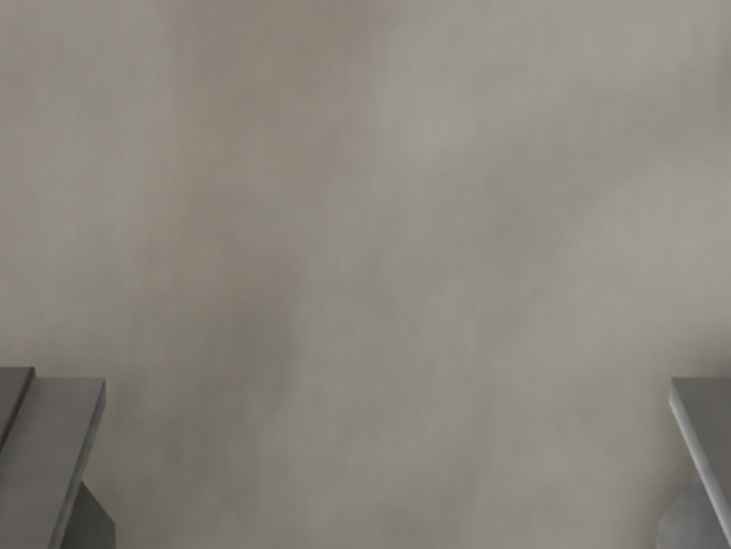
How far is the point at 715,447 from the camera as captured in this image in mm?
135

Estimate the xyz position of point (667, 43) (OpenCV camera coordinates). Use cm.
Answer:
(3.8, -2.9, 17.1)

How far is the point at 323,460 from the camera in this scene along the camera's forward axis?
18.4cm

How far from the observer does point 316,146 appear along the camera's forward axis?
0.582ft

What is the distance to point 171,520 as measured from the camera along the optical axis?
184 mm

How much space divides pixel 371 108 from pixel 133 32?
32 millimetres

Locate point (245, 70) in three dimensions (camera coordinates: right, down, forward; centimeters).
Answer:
(-1.5, -2.6, 17.4)

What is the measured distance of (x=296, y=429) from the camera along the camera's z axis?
0.184 meters

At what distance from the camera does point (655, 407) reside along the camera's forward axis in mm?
177

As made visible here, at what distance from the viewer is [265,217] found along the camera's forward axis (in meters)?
0.179

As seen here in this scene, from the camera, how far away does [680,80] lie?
0.172m

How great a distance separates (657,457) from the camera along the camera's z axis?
0.177 metres

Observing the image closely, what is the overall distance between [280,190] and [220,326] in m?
0.019

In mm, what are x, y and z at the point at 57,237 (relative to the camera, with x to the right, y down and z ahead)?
(-40, -5, 177)
